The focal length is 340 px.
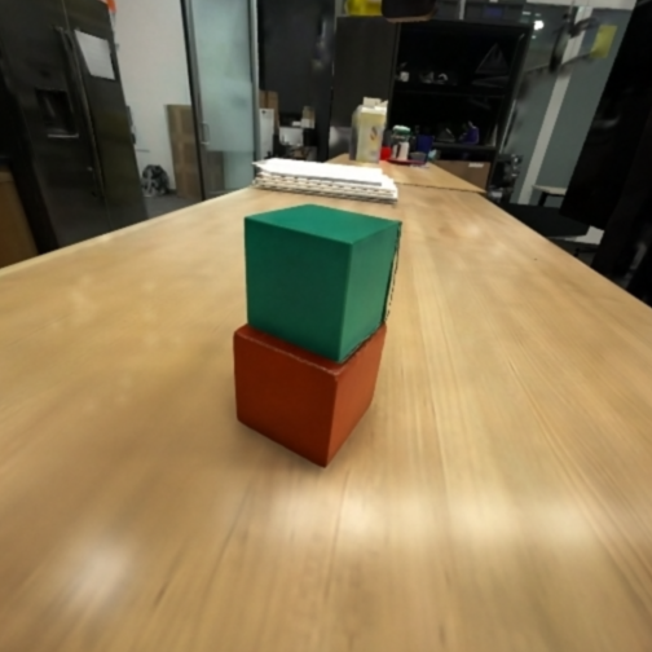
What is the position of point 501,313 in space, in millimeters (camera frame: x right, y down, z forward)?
(152, -11, 299)

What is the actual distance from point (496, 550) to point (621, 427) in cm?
11.9

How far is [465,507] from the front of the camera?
136mm

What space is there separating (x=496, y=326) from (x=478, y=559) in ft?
0.642

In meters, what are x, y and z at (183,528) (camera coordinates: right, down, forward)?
(-0.050, 0.071, 0.120)

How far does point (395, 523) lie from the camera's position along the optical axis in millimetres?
128

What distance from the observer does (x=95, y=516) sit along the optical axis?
12.1cm

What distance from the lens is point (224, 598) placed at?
104 mm

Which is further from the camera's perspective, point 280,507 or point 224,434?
point 224,434

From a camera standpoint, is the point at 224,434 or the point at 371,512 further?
the point at 224,434

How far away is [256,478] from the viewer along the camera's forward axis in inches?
5.50

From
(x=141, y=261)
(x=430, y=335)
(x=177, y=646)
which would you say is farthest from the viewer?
(x=141, y=261)

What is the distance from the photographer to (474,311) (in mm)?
299

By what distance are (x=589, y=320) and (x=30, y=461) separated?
1.285ft

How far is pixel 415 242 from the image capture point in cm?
48.4

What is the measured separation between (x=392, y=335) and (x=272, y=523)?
6.16 inches

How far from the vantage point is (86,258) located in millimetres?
330

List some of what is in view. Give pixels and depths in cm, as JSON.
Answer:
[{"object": "green block", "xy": [339, 285], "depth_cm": 11.3}, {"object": "red-orange block", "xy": [281, 401], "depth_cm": 14.2}]
